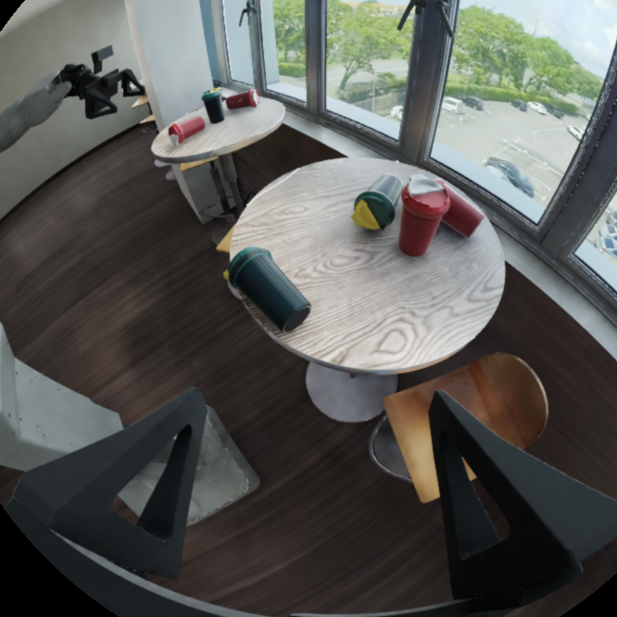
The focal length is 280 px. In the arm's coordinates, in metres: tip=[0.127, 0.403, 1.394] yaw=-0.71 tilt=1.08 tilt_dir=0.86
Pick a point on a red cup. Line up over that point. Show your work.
Red cup: at (426, 208)
Where the gripper would land: (336, 453)
Gap right in the picture ≈ 0.151 m
Gap up in the picture ≈ 0.325 m
Picture right, in the arm's axes = (cos(yaw), sin(yaw)) = (cos(-0.71), sin(-0.71)) = (0.758, -0.652)
Picture up, in the arm's axes = (-sin(yaw), cos(yaw)) = (0.652, 0.758)
Move = gap right * picture right + gap up * picture up = 0.151 * (0.758, -0.652) + 0.325 * (0.652, 0.758) = (0.326, 0.148) m
Target = tip + move = (0.127, 0.403) + (0.326, 0.148) = (0.453, 0.551) m
Length of the move = sqrt(0.326^2 + 0.148^2) = 0.358 m
Already lined up (within 0.02 m)? 0.358 >= 0.02, so no
